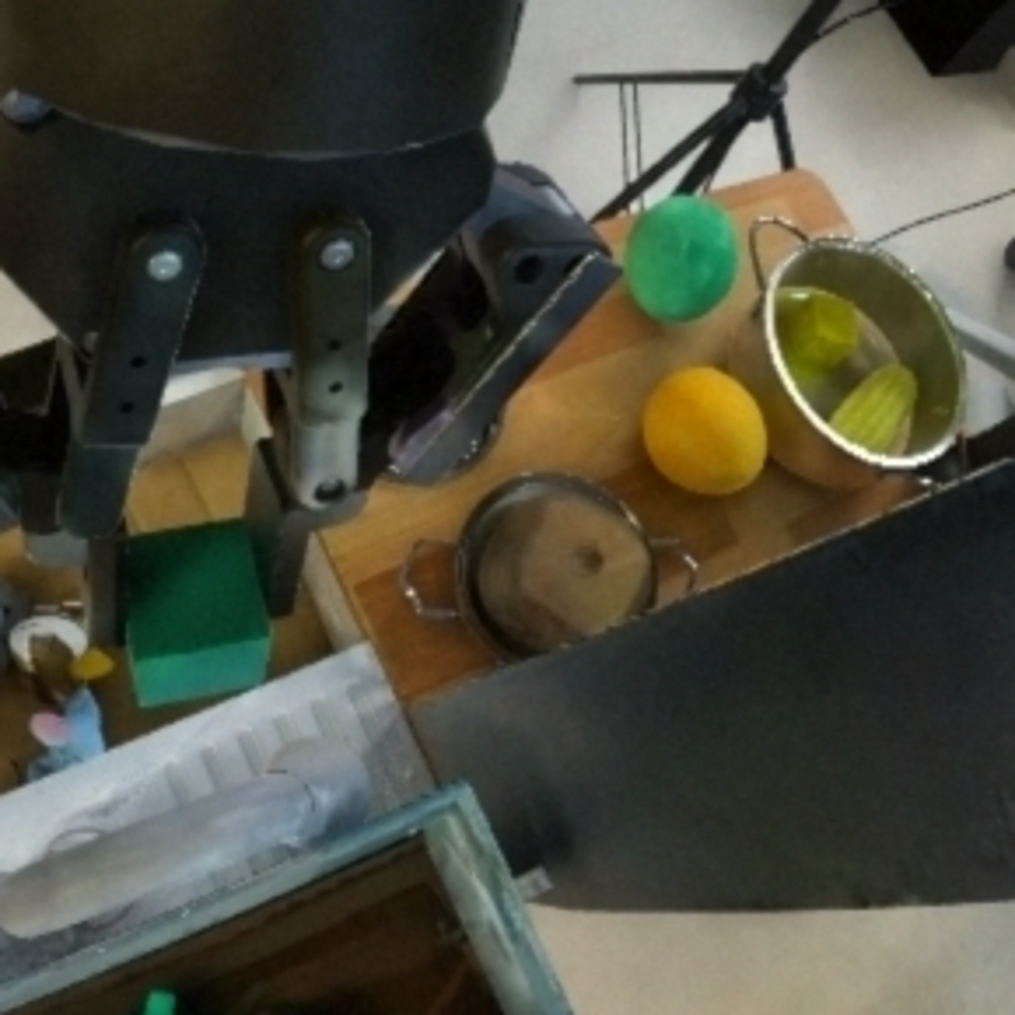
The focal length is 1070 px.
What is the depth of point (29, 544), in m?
0.192
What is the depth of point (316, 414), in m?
0.179
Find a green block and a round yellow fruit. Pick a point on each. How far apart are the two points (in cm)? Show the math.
Green block: pixel (169, 631), depth ≈ 21.6 cm
Round yellow fruit: pixel (726, 446), depth ≈ 49.2 cm
Gap in the image plane ≈ 22.3 cm
Depth gap = 49.2 − 21.6 = 27.6 cm
Straight-line distance = √(gap in the image plane² + depth gap²) = √(22.3² + 27.6²) = 35.5 cm
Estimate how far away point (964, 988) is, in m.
1.104
